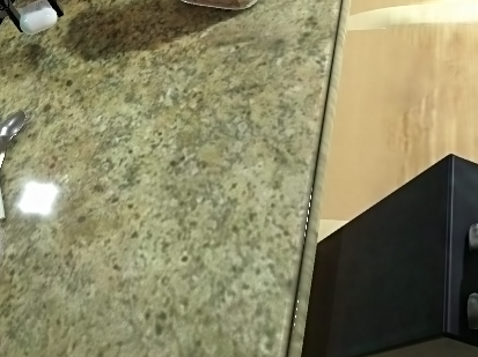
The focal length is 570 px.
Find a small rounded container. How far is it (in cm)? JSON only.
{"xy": [42, 15], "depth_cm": 68.0}
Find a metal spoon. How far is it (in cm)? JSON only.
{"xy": [7, 128], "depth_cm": 66.2}
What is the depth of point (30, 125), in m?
0.678
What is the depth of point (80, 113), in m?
0.669
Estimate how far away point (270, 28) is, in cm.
67.4
